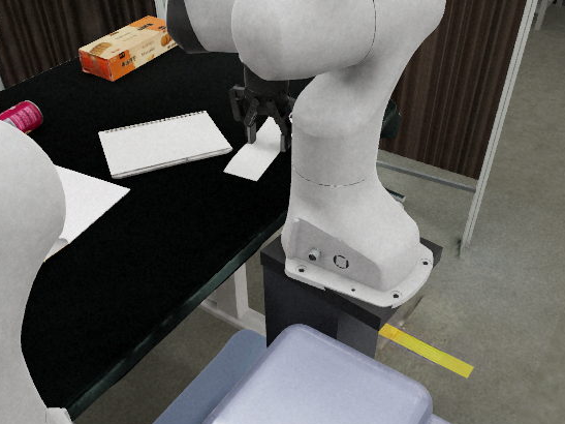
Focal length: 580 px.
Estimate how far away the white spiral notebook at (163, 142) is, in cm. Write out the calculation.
Real size ≈ 21.0 cm
Edges: (105, 156), (218, 129)
Size in pixels = √((218 - 105)² + (156 - 129)²) = 116 px
Distance = focal length · real size / size in pixels = 580 · 21.0 / 116 = 105.0 cm
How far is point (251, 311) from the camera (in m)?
1.697
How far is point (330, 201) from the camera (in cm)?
73.3
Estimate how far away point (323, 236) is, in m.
0.757
